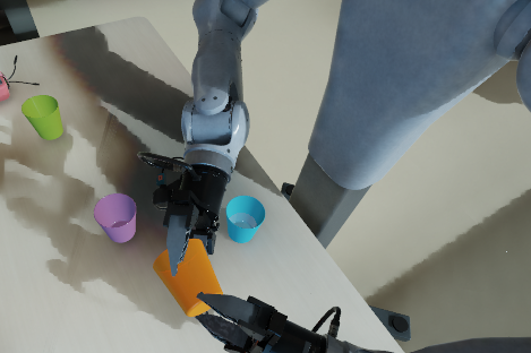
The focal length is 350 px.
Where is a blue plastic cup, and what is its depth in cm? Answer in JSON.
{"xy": [246, 217], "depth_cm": 72.7}
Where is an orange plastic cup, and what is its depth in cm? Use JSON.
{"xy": [187, 289], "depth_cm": 44.0}
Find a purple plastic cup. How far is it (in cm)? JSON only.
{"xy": [117, 211], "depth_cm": 71.0}
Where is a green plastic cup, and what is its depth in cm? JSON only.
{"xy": [48, 108], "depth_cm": 83.1}
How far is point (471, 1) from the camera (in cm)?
35.5
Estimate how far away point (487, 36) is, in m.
0.37
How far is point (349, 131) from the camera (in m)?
0.58
